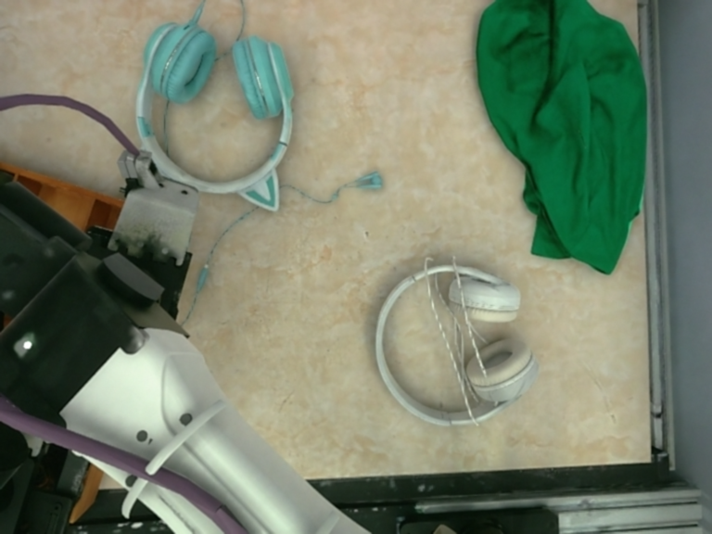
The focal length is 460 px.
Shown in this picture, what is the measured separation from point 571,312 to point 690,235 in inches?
8.04

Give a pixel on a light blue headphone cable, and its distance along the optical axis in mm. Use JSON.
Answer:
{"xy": [375, 184], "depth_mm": 584}

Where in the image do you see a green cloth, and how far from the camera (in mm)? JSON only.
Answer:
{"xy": [602, 92], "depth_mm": 577}

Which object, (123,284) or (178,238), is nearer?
(123,284)

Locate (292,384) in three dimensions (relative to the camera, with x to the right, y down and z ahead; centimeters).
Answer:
(-7.9, 14.6, 57.5)

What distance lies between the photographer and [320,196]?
1.922ft

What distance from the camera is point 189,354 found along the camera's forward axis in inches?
9.45

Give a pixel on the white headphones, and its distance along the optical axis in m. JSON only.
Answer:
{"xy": [504, 359], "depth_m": 0.559}

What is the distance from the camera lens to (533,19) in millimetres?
560

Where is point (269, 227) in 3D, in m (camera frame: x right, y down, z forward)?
(-0.108, -0.049, 0.579)

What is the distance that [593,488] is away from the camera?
24.75 inches

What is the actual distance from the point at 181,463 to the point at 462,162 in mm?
508

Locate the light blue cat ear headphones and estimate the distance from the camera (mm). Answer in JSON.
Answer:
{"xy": [173, 61], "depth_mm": 498}

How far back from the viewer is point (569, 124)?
575 mm

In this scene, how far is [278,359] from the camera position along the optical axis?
575mm

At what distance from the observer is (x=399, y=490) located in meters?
0.59

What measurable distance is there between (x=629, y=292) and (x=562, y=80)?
292mm

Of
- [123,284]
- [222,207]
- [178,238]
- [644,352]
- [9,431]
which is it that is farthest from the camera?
[644,352]

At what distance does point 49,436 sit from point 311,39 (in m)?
0.54

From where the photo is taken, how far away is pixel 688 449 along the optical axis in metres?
0.64

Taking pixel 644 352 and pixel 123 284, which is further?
pixel 644 352
